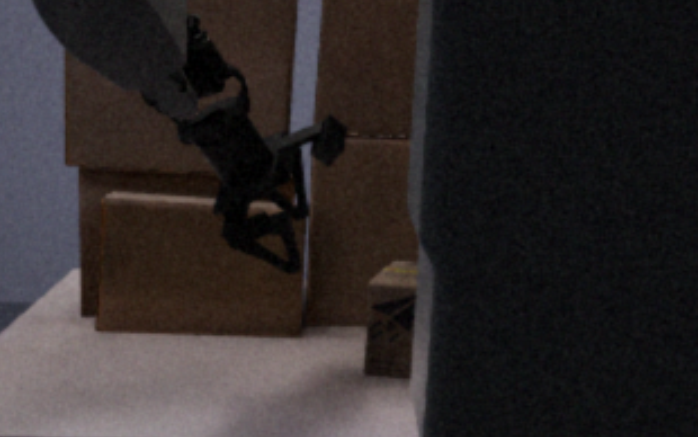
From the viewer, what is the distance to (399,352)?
1150mm

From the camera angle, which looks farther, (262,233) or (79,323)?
(79,323)

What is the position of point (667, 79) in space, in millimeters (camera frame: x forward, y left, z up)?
(600, -170, 73)

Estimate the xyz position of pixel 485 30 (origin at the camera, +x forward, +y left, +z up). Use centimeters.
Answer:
(59.7, -7.2, 9.8)

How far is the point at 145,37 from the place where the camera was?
955 mm

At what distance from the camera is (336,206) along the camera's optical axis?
1.368 metres

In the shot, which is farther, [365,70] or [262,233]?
[365,70]

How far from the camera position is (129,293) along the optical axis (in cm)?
130.1

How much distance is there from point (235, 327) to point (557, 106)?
77.8cm

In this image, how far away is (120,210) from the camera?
1288 millimetres

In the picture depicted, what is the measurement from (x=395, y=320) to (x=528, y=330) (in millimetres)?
534

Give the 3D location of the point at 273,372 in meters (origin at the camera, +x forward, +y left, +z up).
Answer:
(1.164, 0.080, -0.163)

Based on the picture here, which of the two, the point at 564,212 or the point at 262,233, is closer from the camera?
the point at 564,212

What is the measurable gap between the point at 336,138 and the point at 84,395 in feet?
1.122

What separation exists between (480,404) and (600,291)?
0.303ft

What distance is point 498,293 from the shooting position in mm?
616

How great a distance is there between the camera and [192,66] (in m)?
1.016

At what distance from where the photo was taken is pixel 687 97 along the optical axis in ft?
1.973

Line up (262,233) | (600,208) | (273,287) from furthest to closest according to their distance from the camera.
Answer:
(273,287) > (262,233) > (600,208)

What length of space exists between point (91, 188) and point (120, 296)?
0.142 metres

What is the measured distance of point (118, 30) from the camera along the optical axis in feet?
3.107

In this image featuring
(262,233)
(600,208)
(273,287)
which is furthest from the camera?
(273,287)

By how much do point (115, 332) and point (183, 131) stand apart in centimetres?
33.0
